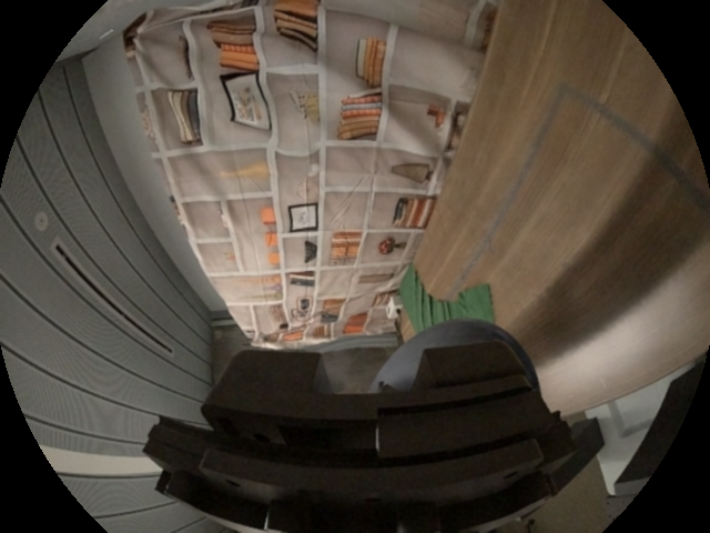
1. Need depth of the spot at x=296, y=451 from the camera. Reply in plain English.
Looks like 0.032 m.
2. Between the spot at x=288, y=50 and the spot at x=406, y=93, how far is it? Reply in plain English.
Looks like 0.309 m.
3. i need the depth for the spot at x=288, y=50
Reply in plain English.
Roughly 0.391 m from the viewpoint.
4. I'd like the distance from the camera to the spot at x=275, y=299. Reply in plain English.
1.070 m from the camera.
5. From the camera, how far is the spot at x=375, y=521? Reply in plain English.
Around 0.025 m.
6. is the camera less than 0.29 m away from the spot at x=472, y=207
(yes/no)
no
